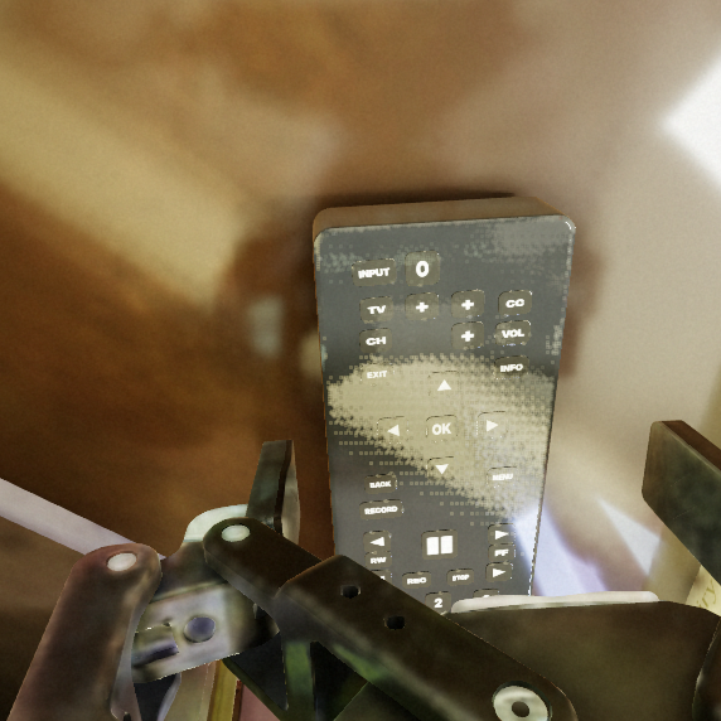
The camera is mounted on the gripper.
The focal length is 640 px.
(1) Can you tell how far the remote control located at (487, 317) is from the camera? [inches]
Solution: 5.8
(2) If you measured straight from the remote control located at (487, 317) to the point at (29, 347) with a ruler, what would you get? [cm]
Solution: 12.0
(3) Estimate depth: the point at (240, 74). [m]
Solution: 0.147
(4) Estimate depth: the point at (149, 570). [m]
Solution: 0.099
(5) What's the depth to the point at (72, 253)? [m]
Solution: 0.161
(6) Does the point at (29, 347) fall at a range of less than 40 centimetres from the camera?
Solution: yes
